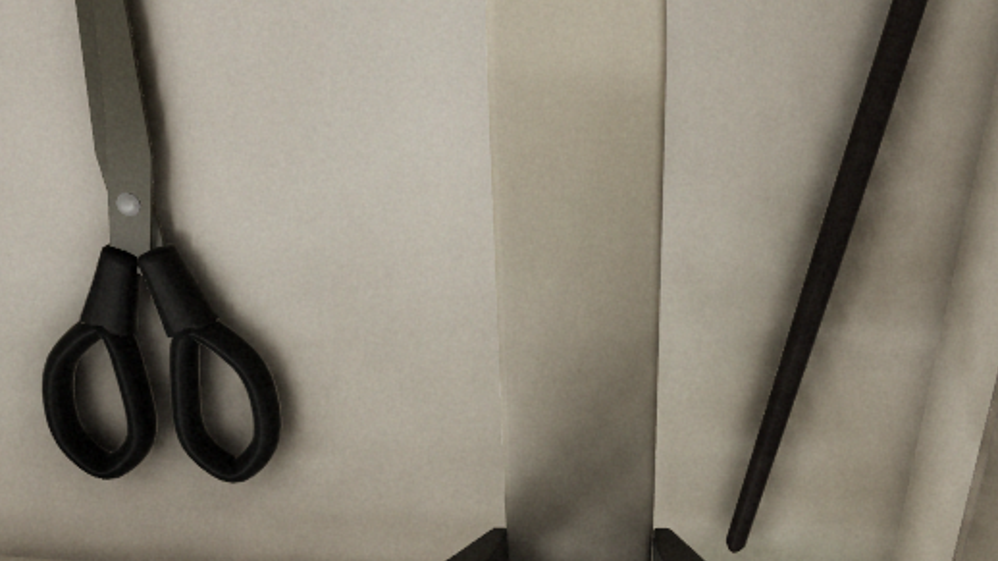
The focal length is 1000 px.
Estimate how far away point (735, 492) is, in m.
0.24
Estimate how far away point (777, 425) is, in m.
0.23
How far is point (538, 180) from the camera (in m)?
0.14
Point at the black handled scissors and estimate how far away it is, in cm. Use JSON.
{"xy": [131, 238], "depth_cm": 21.4}
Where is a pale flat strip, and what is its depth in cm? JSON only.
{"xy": [563, 403], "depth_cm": 15.8}
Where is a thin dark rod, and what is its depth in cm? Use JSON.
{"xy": [785, 392], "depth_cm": 22.4}
